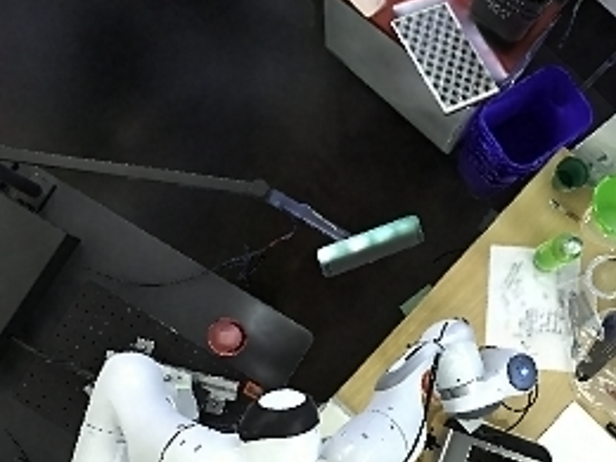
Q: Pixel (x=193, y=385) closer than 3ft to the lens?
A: no
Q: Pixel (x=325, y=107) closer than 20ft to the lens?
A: yes
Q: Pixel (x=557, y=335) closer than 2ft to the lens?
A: no
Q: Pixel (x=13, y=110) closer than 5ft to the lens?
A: no
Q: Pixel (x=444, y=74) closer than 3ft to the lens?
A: no
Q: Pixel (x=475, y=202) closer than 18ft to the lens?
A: yes
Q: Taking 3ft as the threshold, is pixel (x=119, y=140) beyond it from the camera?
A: yes
